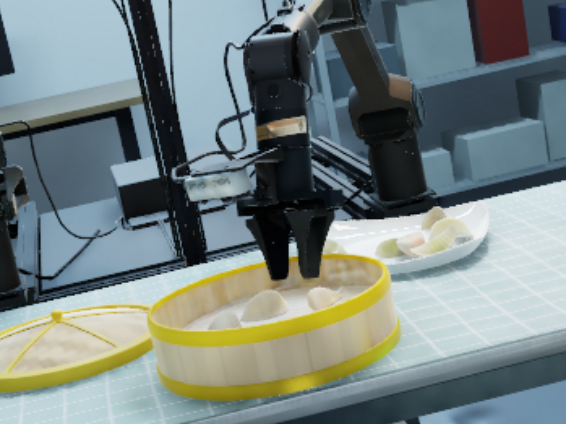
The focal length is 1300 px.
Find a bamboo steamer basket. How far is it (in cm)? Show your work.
Pixel: (318, 346)
Edge pixels: (155, 353), (393, 302)
Size in pixels = sqrt((393 - 155)^2 + (353 - 302)^2) = 243 px
True size: about 24.5 cm
Distance = focal length * true size / size in pixels = 1300 * 24.5 / 243 = 131.1 cm
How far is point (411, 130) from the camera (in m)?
1.830
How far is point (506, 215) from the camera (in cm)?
174.9
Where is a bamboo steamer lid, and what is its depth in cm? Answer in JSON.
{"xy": [5, 353], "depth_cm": 149.0}
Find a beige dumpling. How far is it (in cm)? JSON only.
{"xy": [260, 309], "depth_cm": 140.7}
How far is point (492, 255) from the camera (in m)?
1.572
